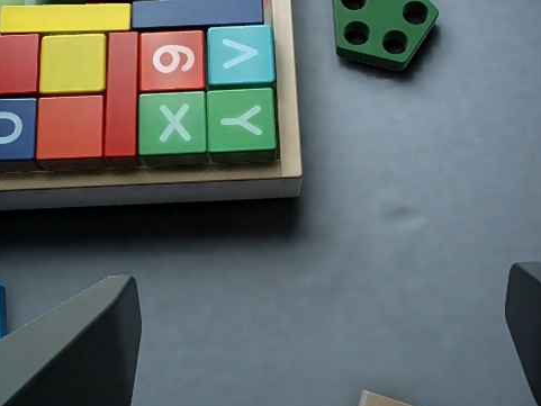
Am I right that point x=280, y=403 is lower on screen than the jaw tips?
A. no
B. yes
B.
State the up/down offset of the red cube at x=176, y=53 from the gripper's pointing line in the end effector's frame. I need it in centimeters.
up by 0.9 cm
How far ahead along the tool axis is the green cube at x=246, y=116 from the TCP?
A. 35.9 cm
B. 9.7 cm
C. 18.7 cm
C.
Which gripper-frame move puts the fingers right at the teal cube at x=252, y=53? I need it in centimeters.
left by 1.4 cm, then up by 0.9 cm, then forward by 20.5 cm
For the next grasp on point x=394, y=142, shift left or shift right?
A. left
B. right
B.
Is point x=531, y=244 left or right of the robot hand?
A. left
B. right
B.
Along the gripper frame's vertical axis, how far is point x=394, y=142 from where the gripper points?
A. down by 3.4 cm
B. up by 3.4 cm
A.
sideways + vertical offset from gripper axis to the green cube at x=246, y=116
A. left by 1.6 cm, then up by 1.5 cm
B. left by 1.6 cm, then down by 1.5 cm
B.
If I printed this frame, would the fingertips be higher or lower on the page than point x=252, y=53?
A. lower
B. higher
A.
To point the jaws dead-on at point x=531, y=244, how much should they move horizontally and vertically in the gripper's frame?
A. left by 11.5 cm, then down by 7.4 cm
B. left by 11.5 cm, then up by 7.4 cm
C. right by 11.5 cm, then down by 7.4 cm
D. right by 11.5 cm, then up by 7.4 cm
C.
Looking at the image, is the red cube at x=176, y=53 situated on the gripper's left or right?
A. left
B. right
A.
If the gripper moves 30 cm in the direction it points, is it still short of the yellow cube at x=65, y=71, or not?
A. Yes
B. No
B.
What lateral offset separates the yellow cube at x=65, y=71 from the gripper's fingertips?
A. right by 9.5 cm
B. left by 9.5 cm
B.
